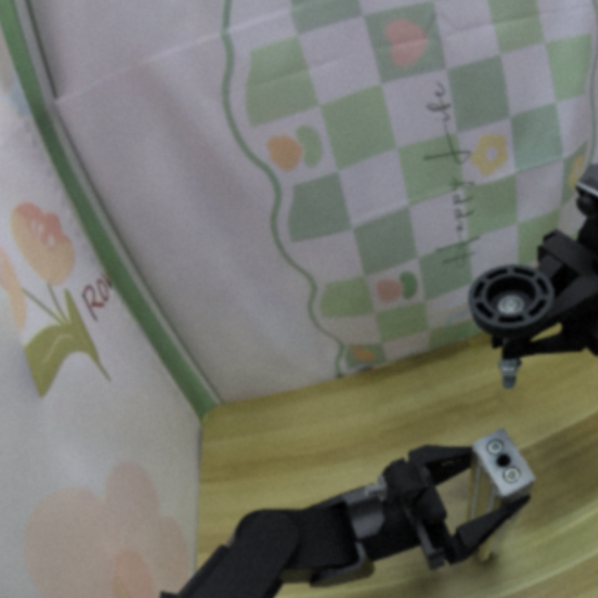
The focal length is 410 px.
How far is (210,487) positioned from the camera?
2.258 feet

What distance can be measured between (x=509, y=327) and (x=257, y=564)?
242 millimetres

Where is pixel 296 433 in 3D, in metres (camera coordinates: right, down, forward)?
(-0.005, 0.253, 0.740)

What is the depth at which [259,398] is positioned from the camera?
827mm

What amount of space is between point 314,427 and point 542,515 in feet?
1.394

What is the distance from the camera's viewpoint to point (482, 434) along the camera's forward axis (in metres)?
0.620

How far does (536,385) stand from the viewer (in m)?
0.645

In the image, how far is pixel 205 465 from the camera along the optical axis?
0.728 m

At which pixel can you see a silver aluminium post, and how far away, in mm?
(496, 458), 300 mm

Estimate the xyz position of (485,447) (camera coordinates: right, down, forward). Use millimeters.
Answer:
(156, 134, 312)

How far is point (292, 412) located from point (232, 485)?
0.184 meters

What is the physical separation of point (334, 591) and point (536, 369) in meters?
0.511

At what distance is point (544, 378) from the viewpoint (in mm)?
649

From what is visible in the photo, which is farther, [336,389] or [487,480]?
[336,389]

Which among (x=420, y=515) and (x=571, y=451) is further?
(x=571, y=451)

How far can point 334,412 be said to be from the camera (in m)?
0.752

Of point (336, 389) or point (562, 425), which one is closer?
point (562, 425)

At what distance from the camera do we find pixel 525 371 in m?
0.676
